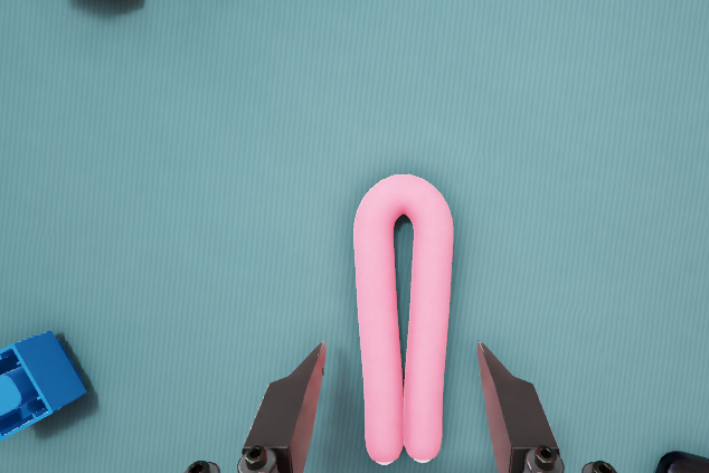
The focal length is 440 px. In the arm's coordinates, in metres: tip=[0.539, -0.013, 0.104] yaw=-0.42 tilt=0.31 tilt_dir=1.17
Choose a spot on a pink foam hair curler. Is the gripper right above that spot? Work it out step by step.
Pink foam hair curler: at (380, 213)
Spot straight below the gripper: (400, 328)
Offset right in the image: about -0.008 m
Offset up in the image: about 0.051 m
Image right, in the arm's axes = (cos(yaw), sin(yaw)) = (cos(-0.42), sin(-0.42)) = (0.913, -0.408)
Image up, in the arm's axes = (-sin(yaw), cos(yaw)) = (0.408, 0.913)
Move = offset right * image right + offset up * image up = -0.008 * (0.913, -0.408) + 0.051 * (0.408, 0.913) = (0.014, 0.050) m
New position = tip + move = (0.539, -0.013) + (0.014, 0.050) = (0.553, 0.037) m
Length of the move = sqrt(0.014^2 + 0.050^2) = 0.052 m
Lined up (within 0.02 m)? 0.052 >= 0.02, so no
